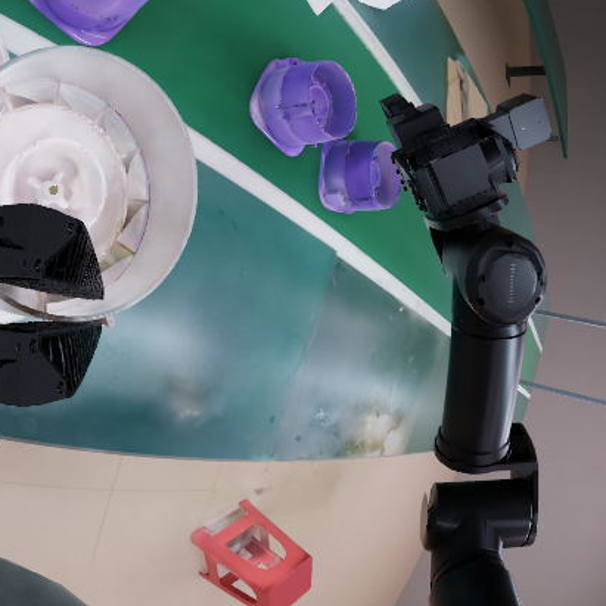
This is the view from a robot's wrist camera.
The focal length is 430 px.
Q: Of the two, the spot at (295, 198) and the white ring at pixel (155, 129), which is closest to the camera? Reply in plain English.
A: From the camera's viewpoint, the closer of the spot at (295, 198) and the white ring at pixel (155, 129) is the white ring at pixel (155, 129).
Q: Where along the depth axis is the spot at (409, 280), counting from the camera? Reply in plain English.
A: The range from the camera to the spot at (409, 280) is 1051 mm.
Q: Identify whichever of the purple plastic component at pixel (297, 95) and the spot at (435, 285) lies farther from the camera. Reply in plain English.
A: Comparing the purple plastic component at pixel (297, 95) with the spot at (435, 285), the object at greater depth is the spot at (435, 285).
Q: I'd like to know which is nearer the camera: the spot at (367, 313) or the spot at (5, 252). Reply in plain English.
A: Of the spot at (5, 252) and the spot at (367, 313), the one nearer the lens is the spot at (5, 252).
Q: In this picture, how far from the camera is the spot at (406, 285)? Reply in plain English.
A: The spot at (406, 285) sits 1042 mm from the camera.
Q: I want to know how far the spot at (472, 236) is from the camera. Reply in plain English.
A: The camera depth at the spot at (472, 236) is 354 mm.
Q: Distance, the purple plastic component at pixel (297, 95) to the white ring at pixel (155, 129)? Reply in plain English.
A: In the real scene, the purple plastic component at pixel (297, 95) and the white ring at pixel (155, 129) are separated by 398 mm, point to point.
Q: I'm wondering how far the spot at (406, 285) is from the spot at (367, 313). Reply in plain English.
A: The 3D distance between the spot at (367, 313) and the spot at (406, 285) comes to 190 mm.
